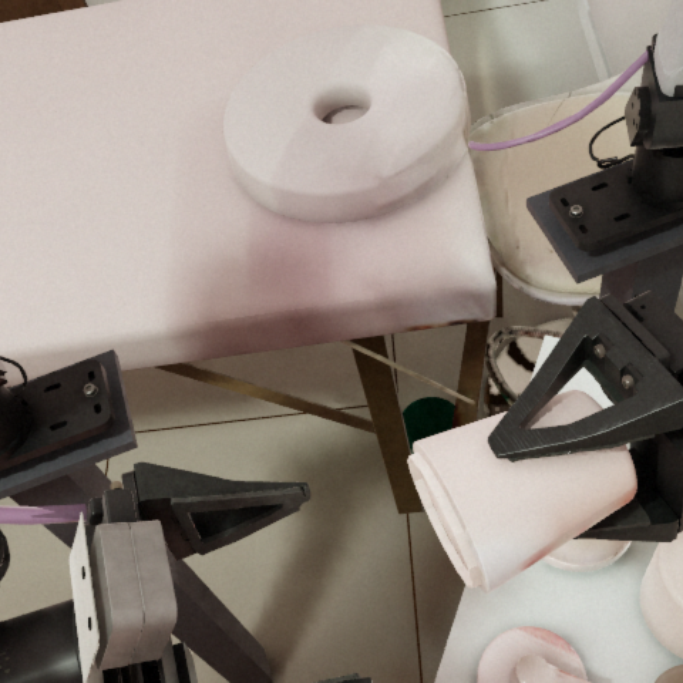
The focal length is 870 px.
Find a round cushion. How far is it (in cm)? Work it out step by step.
Location: (417, 93)
Opposite edges: (227, 153), (466, 93)
Span in the image = sqrt((466 - 227)^2 + (153 - 93)^2) = 246 px
Actual span: about 29.5 cm
Depth = focal length * actual span / span in the image = 870 * 29.5 / 246 = 104.3 cm
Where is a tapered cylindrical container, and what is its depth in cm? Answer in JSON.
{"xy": [511, 508], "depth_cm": 37.2}
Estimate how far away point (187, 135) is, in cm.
115.1
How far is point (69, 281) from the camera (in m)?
1.04
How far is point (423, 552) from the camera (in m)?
1.55
